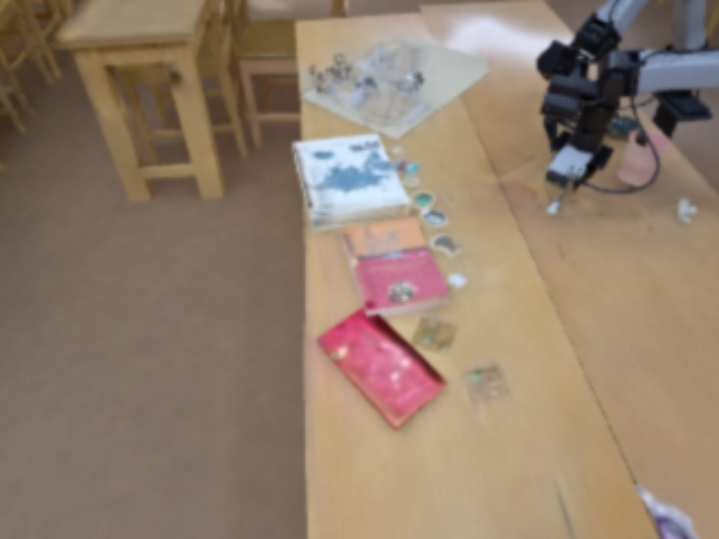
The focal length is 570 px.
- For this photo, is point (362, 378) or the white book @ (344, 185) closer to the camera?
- Point (362, 378)
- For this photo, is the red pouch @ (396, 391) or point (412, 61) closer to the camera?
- The red pouch @ (396, 391)
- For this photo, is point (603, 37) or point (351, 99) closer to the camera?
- Point (603, 37)
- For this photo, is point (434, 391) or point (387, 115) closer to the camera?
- Point (434, 391)
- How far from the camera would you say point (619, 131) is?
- 1.37 m
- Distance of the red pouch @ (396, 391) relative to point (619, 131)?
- 0.91 m
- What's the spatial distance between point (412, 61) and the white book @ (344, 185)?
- 0.67 m
